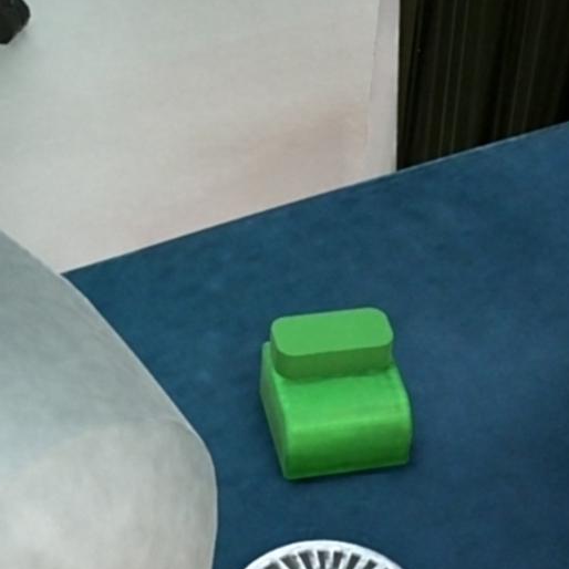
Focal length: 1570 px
I want to know how far the green block at pixel (357, 405) is from the camera. -> 30.2 in
how far is it the green block at pixel (357, 405) to the spot at pixel (106, 270) -> 7.5 in
Which is nearer to the camera, would you say: the spot at pixel (314, 566) or the spot at pixel (371, 280)? -> the spot at pixel (314, 566)
Answer this for the image: the spot at pixel (125, 371) closer to the camera than the spot at pixel (271, 406)? -> yes
Checking: how far is the spot at pixel (154, 324) from my camera right now? -> 33.6 in
Could you check if the spot at pixel (373, 492) is closer to the camera than 13 in? -> no
What distance separates the spot at pixel (106, 270) from the camera? -> 34.8 in
